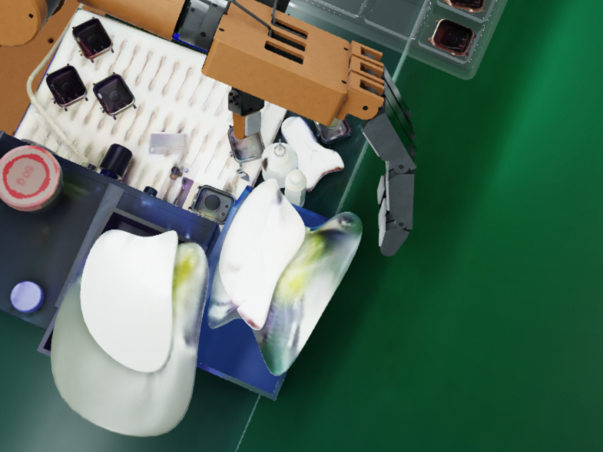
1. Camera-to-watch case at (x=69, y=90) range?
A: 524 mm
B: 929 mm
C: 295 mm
B: 929 mm
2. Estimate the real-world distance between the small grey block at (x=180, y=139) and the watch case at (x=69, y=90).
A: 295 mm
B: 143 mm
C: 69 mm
B: 143 mm
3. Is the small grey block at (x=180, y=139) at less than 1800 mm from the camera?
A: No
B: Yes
B: Yes
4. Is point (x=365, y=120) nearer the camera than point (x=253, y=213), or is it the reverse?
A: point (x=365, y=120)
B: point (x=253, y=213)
A: point (x=365, y=120)
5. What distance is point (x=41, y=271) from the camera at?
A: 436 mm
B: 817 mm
B: 817 mm
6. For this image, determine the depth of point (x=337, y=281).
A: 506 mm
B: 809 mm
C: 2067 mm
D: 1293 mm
B: 809 mm
